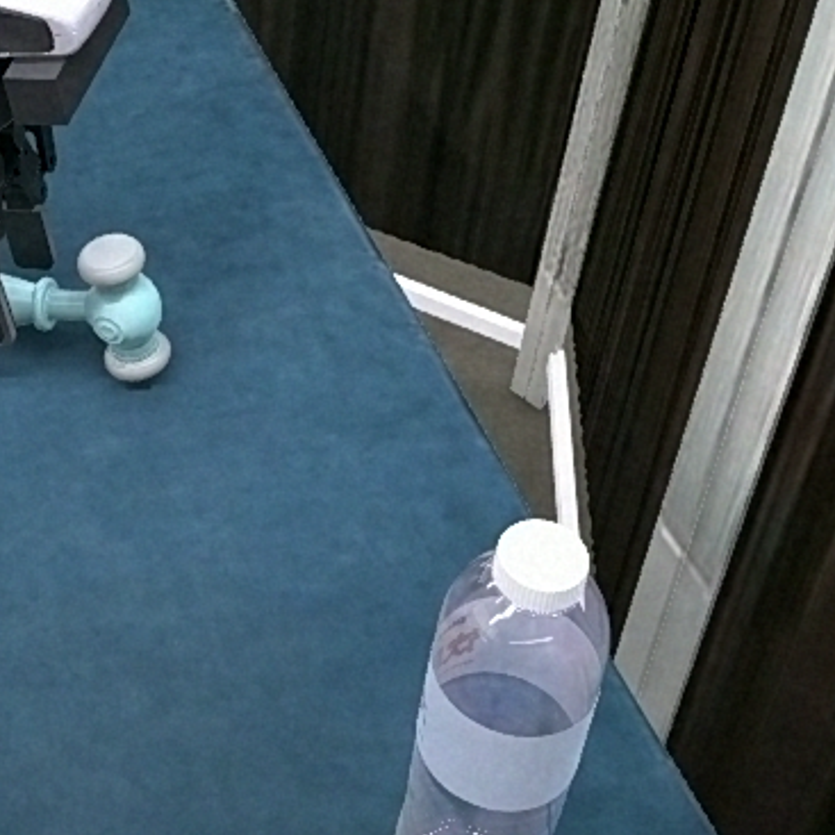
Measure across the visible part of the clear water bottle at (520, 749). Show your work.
Actual size: about 5.9 cm
Endpoints: (416, 724), (577, 764)
Size in the image = sqrt((577 - 416)^2 + (764 - 724)^2) = 166 px
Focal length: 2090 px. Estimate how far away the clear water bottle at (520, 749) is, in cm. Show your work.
Distance = focal length * actual size / size in the image = 2090 * 5.9 / 166 = 74.3 cm
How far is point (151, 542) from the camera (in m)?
0.980
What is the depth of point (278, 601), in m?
0.957
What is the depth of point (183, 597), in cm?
95.7
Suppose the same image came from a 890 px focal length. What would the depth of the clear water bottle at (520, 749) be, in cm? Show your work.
Distance = focal length * actual size / size in the image = 890 * 5.9 / 166 = 31.6 cm
